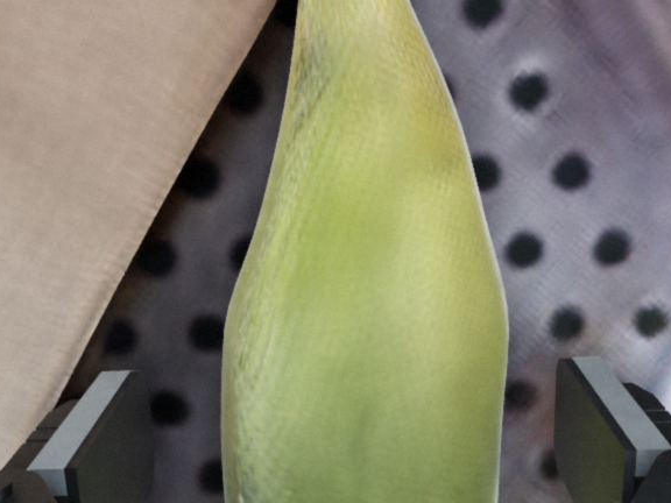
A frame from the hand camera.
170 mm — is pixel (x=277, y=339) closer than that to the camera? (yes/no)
Yes
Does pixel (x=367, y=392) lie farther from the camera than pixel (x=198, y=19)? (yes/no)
No
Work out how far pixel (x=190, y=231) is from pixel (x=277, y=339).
44 mm or so.
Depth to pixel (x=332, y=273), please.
Its depth is about 110 mm.
